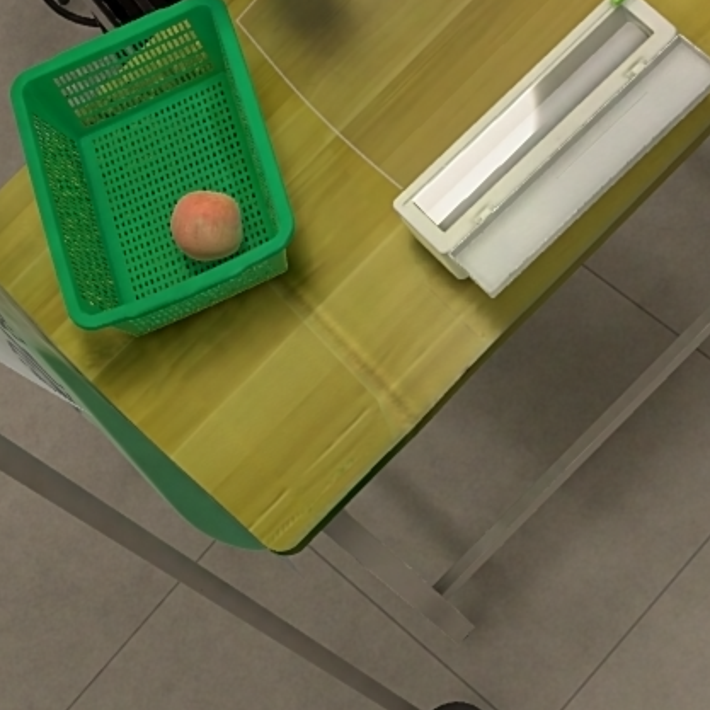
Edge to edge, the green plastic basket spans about 28 cm.
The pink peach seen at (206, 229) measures 8 cm across.
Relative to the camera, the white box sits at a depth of 192 cm.
